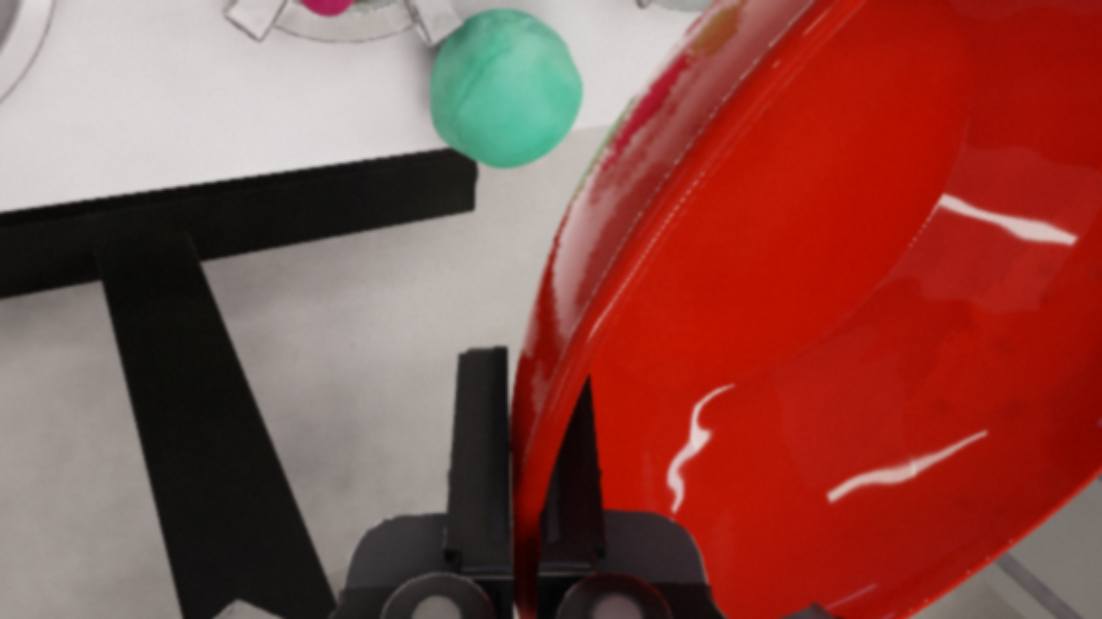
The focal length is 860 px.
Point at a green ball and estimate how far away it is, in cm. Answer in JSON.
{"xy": [508, 83], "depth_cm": 34.3}
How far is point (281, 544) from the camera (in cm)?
50.3
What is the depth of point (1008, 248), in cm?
18.2
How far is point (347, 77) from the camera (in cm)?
36.9
